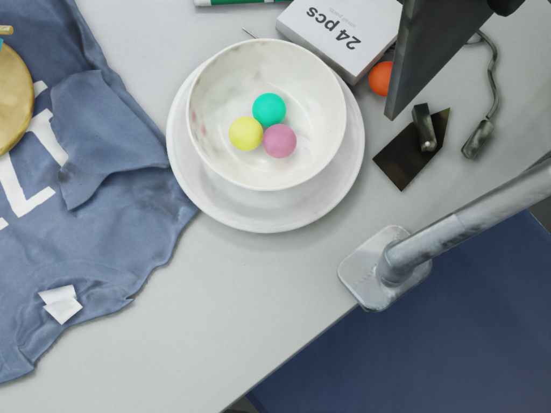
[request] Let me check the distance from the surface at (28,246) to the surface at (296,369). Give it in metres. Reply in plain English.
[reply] Around 0.44 m.
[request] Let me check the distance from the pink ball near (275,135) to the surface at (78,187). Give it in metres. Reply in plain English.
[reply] Around 0.23 m.
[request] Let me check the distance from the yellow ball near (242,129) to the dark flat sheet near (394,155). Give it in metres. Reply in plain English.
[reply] Around 0.18 m.
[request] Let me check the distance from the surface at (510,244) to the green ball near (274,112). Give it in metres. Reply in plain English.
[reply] Around 0.48 m.
